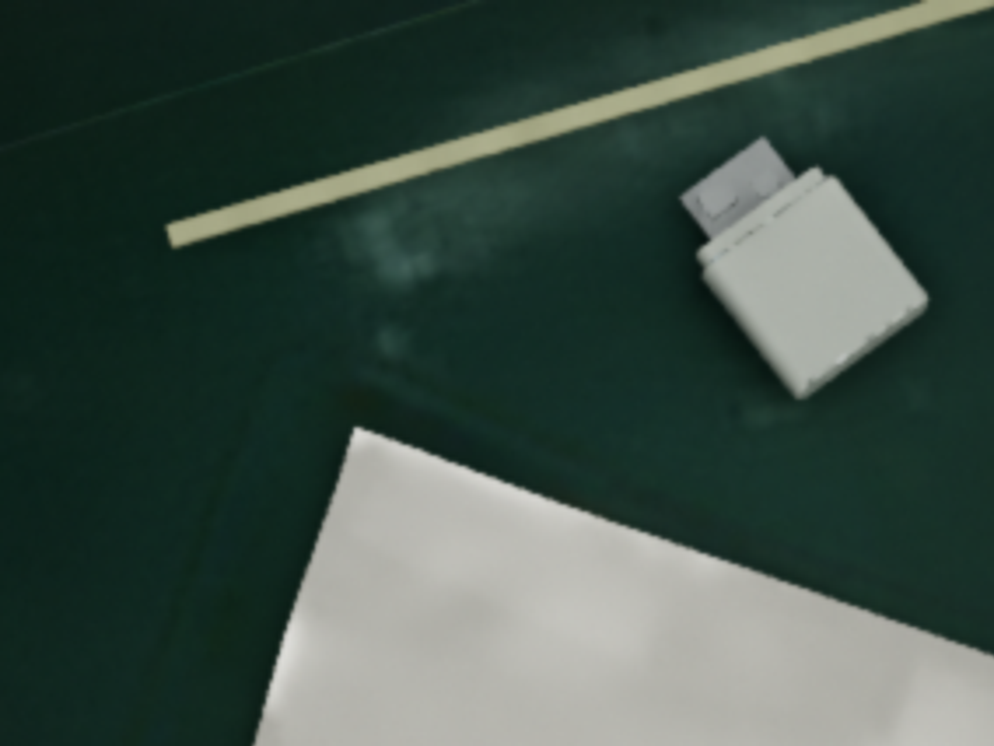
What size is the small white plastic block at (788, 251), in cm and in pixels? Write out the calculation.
True size ≈ 6.1 cm
Edges: (721, 164), (866, 353)
Size in pixels = √((866 − 721)² + (353 − 164)²) = 238 px
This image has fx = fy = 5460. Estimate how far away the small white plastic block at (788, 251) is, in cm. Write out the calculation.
Depth = focal length × true size ÷ size in pixels = 5460 × 6.1 ÷ 238 = 139.9 cm
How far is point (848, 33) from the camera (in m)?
1.365
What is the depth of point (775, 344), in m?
1.339
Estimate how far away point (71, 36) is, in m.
1.383
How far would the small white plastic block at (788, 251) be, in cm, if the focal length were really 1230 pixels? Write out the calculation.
Depth = focal length × true size ÷ size in pixels = 1230 × 6.1 ÷ 238 = 31.5 cm
